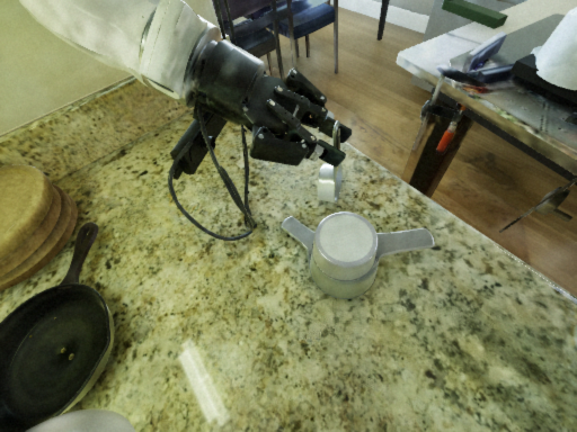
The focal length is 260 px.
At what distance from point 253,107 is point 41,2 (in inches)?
7.95

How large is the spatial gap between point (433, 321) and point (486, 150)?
5.686 ft

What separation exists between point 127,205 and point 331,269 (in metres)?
0.375

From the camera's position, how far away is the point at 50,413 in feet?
0.923

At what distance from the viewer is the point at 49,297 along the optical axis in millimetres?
338

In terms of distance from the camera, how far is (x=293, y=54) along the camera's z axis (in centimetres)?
189.0

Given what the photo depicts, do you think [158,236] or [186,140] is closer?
[186,140]

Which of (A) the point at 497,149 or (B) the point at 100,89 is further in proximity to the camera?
(A) the point at 497,149

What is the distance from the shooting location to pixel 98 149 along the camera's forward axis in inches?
19.95

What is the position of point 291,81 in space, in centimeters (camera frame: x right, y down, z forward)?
(0.3, -16.3, 30.9)

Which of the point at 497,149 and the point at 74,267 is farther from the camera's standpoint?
the point at 497,149

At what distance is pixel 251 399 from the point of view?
0.270m

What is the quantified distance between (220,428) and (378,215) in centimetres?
31.6

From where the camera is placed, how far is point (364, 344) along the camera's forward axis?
0.285m

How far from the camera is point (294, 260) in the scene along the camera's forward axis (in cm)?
34.9

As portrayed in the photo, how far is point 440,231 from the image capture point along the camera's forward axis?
34.7 centimetres

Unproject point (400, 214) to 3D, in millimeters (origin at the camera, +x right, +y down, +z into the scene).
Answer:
(162, -2, 368)
